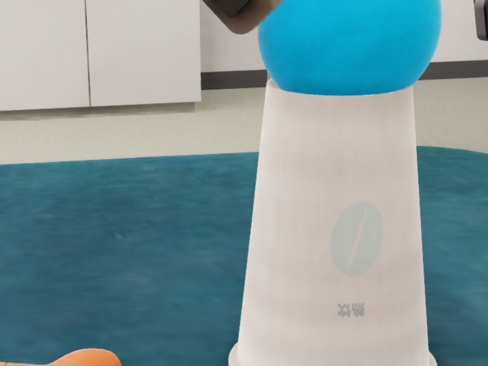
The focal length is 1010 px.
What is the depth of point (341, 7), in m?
0.317
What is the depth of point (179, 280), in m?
0.468
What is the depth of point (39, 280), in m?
0.471
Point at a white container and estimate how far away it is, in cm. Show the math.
Pixel: (367, 285)
Opposite edges: (251, 228), (420, 228)
Size in the image = 420 − 251 = 169 px
Actual size ≈ 5.8 cm
Depth = focal length × actual size / size in the image = 1010 × 5.8 / 169 = 34.7 cm
